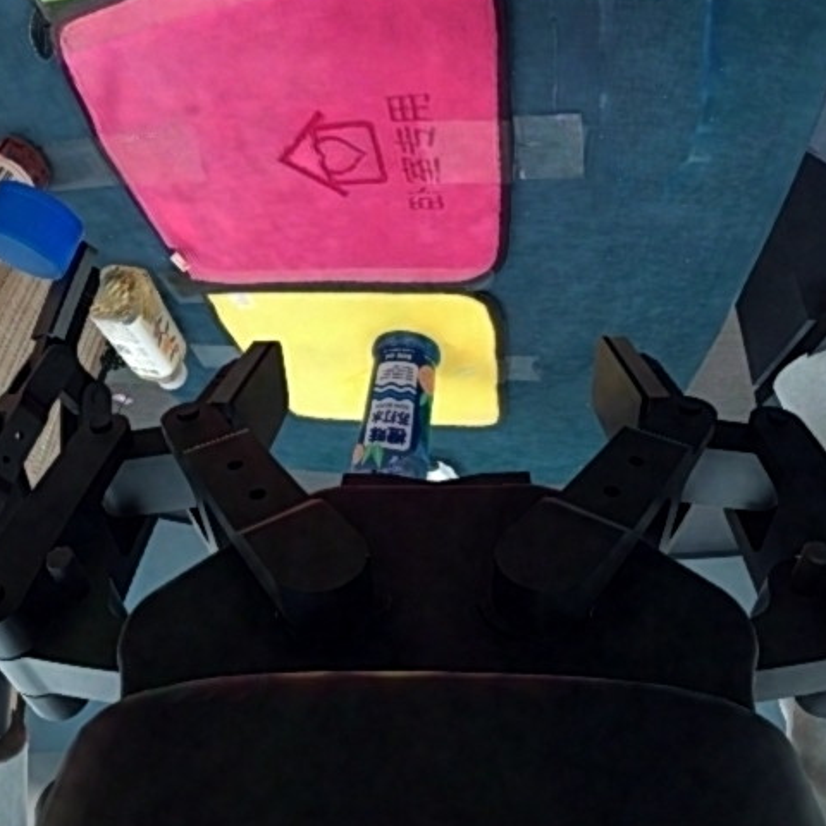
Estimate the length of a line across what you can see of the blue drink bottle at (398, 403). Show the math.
Real size ≈ 6.1 cm
Opposite edges: (366, 400), (431, 407)
Apparent size = √((431 − 366)² + (407 − 400)²) = 65 px
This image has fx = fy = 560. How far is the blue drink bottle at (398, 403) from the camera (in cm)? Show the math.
Depth = focal length × real size ÷ apparent size = 560 × 6.1 ÷ 65 = 52.6 cm
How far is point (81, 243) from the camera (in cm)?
17.0
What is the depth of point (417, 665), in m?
0.05
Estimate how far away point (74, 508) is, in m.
0.07
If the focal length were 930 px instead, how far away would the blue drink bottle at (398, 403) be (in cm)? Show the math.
Depth = focal length × real size ÷ apparent size = 930 × 6.1 ÷ 65 = 87.3 cm
